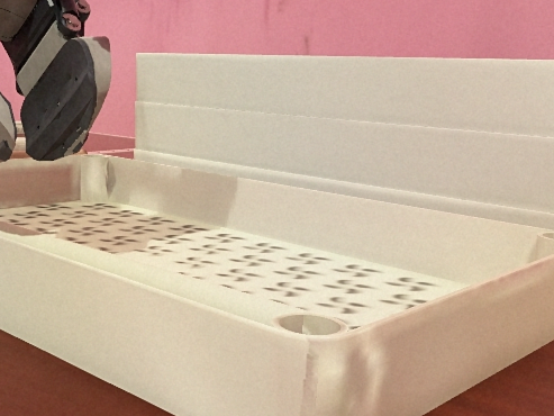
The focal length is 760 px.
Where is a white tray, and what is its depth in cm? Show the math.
Position in the image: (459, 100)
Edge pixels: (367, 121), (369, 57)
Apparent span = sqrt((369 - 367)**2 + (121 - 57)**2) = 64 px
Actual span ~ 3.3 cm
Depth = focal length * actual span / apparent span = 760 * 3.3 / 64 = 39.2 cm
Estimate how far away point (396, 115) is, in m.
0.39
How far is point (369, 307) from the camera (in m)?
0.29
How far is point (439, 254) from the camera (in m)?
0.34
